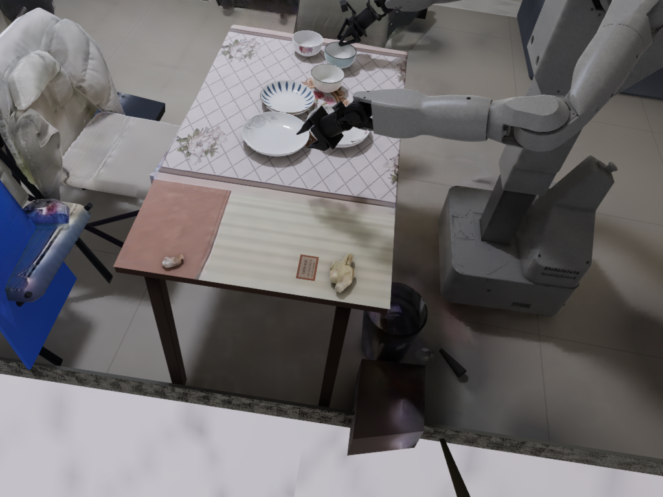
[INFO] camera-to-white plate @ column 273, row 137 distance (meters): 1.77
[INFO] the white bowl @ column 309, row 44 depth value (meters): 2.13
[INFO] point column 654, row 180 z distance from camera (meters): 3.02
[INFO] depth of point column 475, row 93 (meters): 3.38
[INFO] point column 280, row 233 to the white plate @ column 273, row 137 straight line (meters): 0.40
